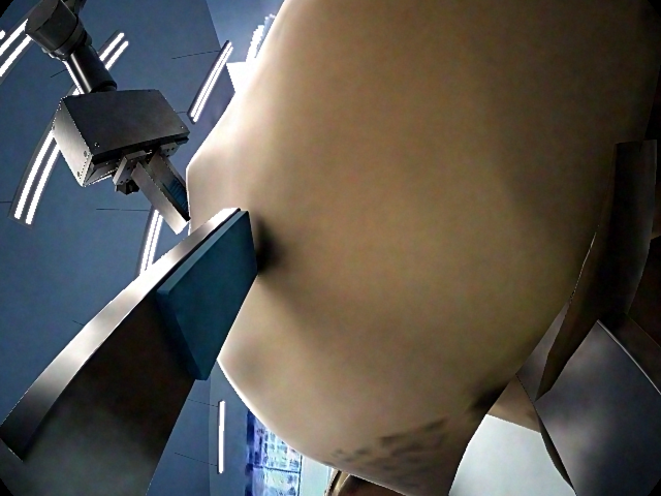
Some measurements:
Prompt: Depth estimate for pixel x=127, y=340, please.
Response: roughly 30 millimeters

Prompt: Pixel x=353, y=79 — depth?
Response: roughly 40 millimeters

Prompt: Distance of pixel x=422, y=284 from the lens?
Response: roughly 42 millimeters

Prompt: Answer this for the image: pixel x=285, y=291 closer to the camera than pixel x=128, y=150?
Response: yep

